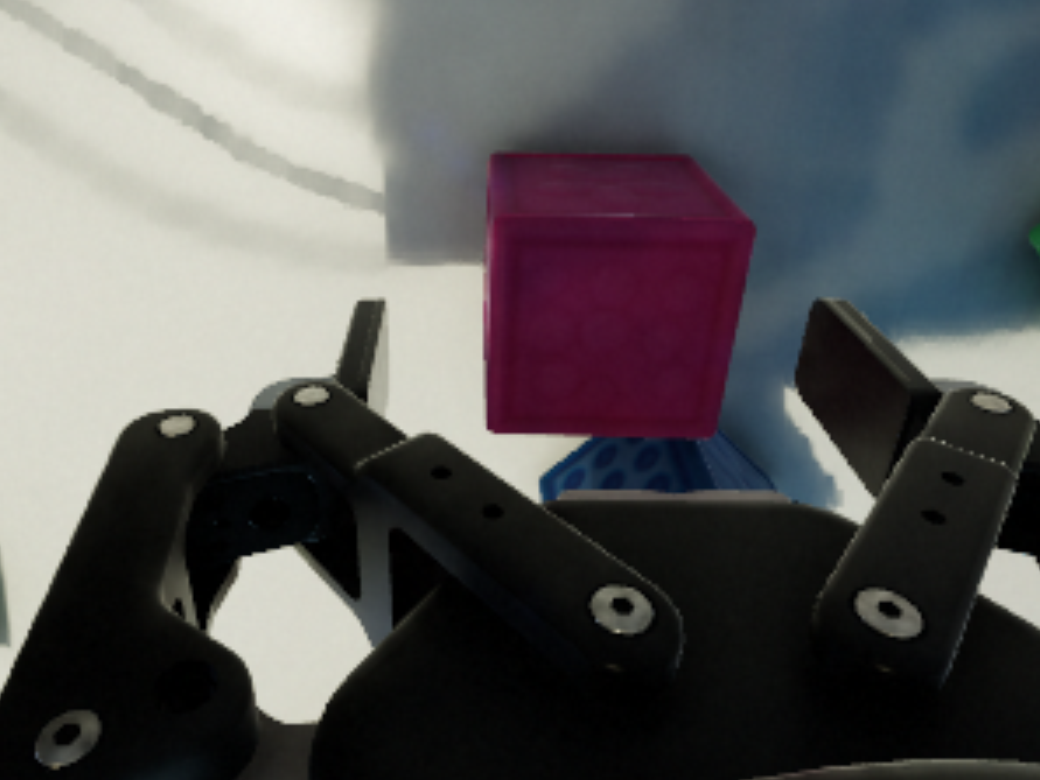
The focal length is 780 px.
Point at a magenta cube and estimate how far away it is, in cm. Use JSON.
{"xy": [586, 358], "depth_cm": 17.2}
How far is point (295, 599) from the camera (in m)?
0.283
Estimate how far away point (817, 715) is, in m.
0.072
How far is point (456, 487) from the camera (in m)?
0.091
